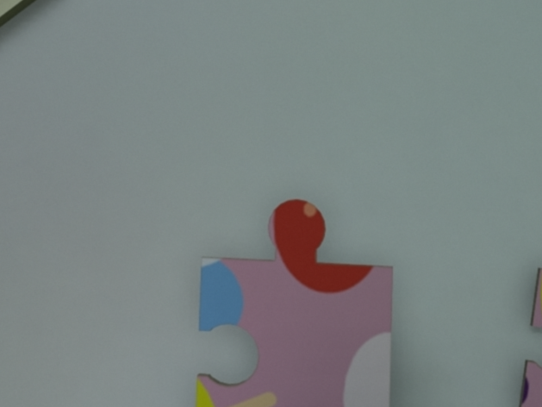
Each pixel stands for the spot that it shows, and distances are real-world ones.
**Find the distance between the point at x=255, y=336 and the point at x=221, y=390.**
0.010 m

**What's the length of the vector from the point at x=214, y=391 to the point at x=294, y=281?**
0.021 m

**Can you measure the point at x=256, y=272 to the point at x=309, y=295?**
0.009 m

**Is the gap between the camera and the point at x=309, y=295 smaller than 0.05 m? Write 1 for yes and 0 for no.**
0

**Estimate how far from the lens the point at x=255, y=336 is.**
0.113 m

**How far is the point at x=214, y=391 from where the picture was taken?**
0.113 m

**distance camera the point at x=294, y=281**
0.112 m

